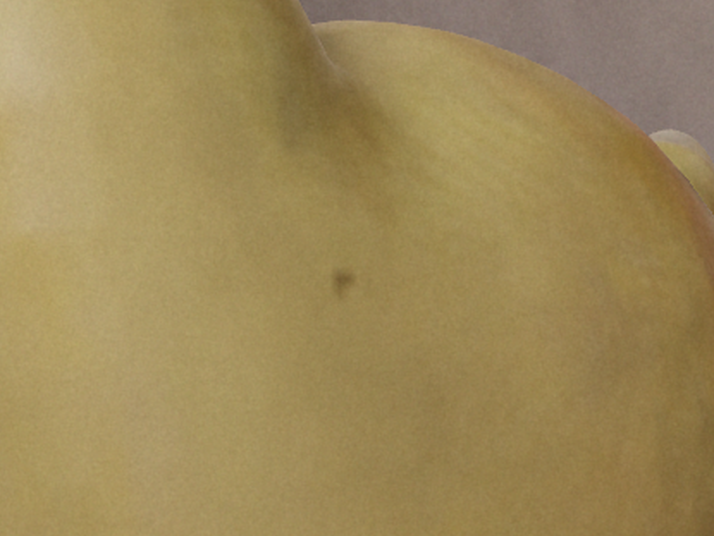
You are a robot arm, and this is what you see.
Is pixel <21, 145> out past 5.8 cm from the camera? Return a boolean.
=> true
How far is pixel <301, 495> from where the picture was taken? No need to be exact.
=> 8 cm
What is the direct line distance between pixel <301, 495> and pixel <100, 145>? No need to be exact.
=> 2 cm
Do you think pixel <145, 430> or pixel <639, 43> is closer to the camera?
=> pixel <145, 430>
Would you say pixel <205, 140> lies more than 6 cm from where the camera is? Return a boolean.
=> true
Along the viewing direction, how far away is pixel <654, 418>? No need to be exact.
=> 9 cm
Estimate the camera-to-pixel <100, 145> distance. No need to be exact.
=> 8 cm
